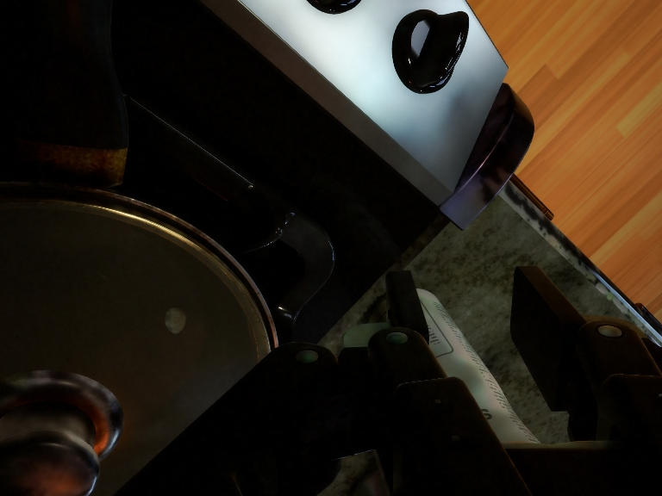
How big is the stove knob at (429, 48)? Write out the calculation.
Real span: about 4.7 cm
Edge pixels: (427, 93), (431, 10)
Span in the image = sqrt((431 - 427)^2 + (93 - 10)^2) = 83 px
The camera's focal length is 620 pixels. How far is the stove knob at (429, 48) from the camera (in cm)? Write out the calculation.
Depth = focal length * real span / span in the image = 620 * 4.7 / 83 = 35.1 cm
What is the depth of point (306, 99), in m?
0.33
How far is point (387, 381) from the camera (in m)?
0.11
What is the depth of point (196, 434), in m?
0.10
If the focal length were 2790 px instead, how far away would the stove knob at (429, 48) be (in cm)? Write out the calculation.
Depth = focal length * real span / span in the image = 2790 * 4.7 / 83 = 158.0 cm
